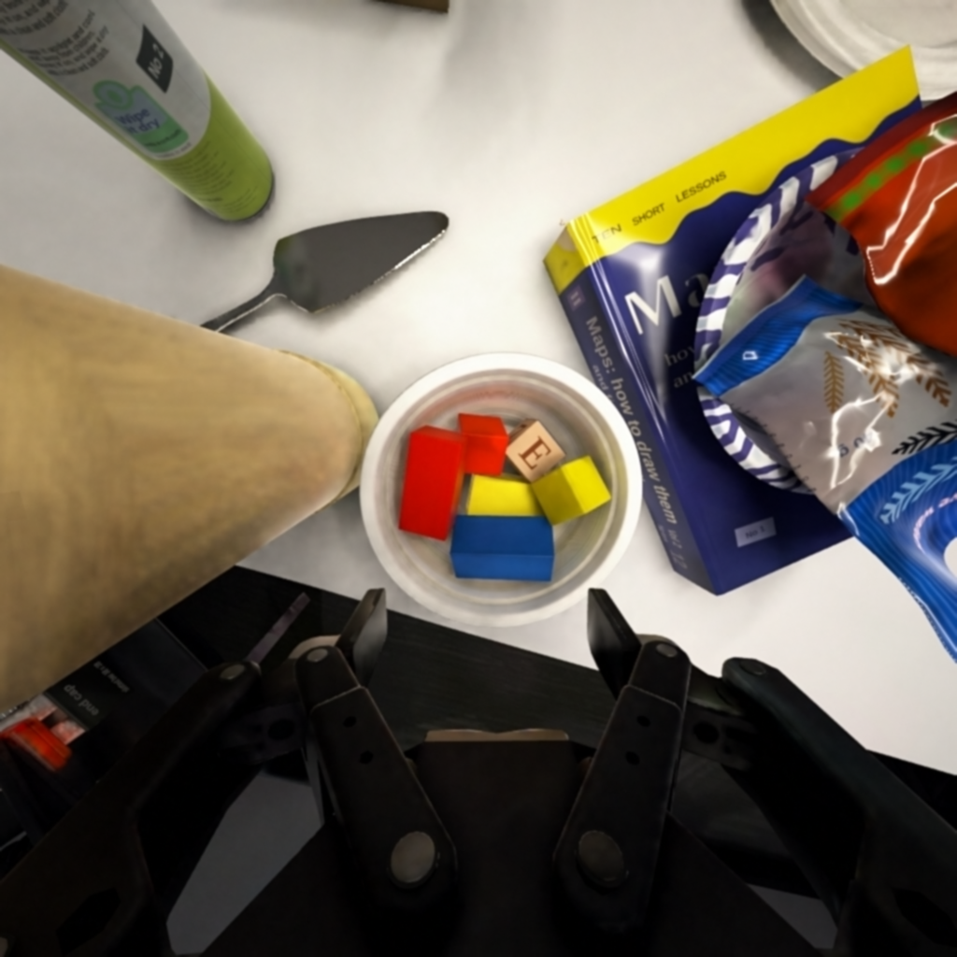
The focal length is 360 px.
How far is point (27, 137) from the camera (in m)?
0.211
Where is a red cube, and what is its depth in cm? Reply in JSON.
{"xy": [481, 440], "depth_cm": 20.7}
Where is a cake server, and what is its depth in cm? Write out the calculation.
Position in the image: (358, 249)
Edge pixels: (308, 229), (335, 304)
Size in pixels = sqrt((335 - 308)**2 + (304 - 229)**2) = 80 px
True size ~ 4.6 cm
Distance = focal length * true size / size in pixels = 360 * 4.6 / 80 = 20.7 cm
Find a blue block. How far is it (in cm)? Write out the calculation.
Position in the image: (474, 551)
Edge pixels: (450, 546), (554, 548)
Size in pixels = sqrt((554 - 450)**2 + (548 - 546)**2) = 104 px
True size ~ 5.9 cm
Distance = focal length * true size / size in pixels = 360 * 5.9 / 104 = 20.4 cm
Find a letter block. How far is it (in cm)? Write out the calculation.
Position in the image: (527, 457)
Edge pixels: (512, 466), (549, 433)
Size in pixels = sqrt((549 - 512)**2 + (466 - 433)**2) = 50 px
True size ~ 3.1 cm
Distance = focal length * true size / size in pixels = 360 * 3.1 / 50 = 22.3 cm
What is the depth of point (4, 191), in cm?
21.6
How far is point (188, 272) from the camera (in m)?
0.227
